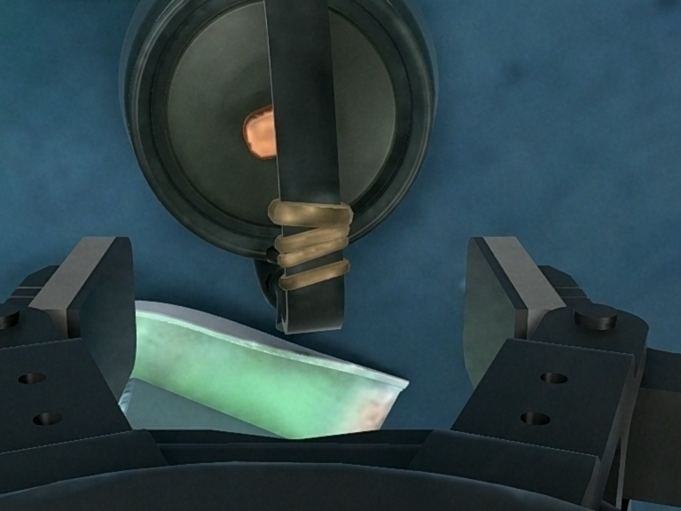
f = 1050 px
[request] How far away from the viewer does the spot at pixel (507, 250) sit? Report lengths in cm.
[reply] 15.5 cm
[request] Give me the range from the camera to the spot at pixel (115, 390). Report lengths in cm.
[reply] 15.3 cm
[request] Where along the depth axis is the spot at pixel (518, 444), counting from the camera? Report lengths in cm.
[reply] 7.8 cm
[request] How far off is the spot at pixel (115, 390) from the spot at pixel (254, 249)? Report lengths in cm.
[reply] 12.9 cm
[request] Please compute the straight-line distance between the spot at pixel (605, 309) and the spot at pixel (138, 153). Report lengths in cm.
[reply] 17.1 cm
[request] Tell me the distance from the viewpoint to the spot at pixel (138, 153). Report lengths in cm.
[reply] 26.9 cm
